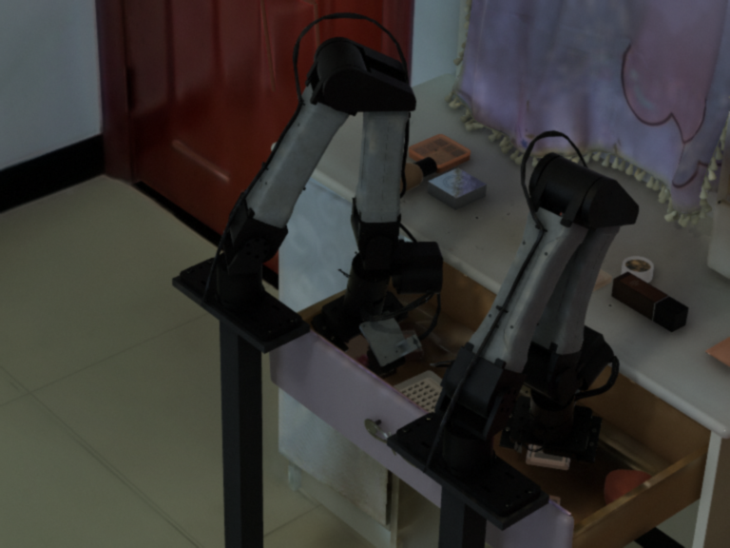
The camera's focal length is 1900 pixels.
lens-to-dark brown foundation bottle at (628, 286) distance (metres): 2.67
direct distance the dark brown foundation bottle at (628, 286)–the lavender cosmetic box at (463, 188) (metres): 0.35
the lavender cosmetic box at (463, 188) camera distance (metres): 2.89
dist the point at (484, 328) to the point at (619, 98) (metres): 0.76
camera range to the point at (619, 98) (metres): 2.93
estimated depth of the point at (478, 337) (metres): 2.31
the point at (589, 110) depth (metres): 2.95
